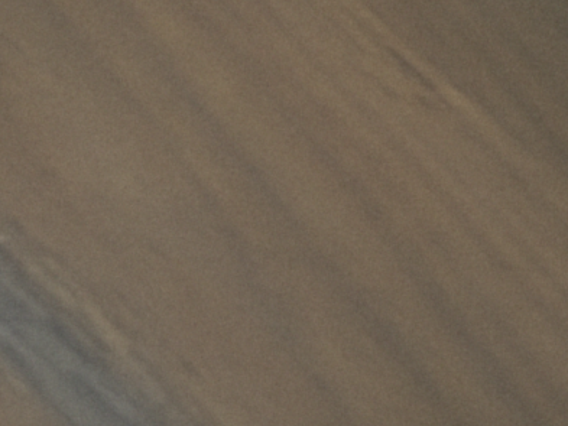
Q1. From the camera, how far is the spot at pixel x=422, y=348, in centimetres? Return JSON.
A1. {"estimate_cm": 91.4}

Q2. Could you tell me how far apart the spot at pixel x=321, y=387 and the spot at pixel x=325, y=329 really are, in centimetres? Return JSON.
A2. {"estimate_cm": 1.4}

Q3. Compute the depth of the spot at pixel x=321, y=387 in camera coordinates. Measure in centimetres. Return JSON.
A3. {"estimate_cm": 90.5}

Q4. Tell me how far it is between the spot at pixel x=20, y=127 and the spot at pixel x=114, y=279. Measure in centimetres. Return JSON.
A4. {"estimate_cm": 4.1}

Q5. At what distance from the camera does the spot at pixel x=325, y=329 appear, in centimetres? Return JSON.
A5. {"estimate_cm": 91.5}

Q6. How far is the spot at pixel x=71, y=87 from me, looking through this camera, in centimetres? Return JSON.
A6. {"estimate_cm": 95.7}

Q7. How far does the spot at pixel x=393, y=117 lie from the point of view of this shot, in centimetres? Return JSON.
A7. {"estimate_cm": 95.6}

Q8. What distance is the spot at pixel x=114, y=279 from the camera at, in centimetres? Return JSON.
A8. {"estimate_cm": 92.1}

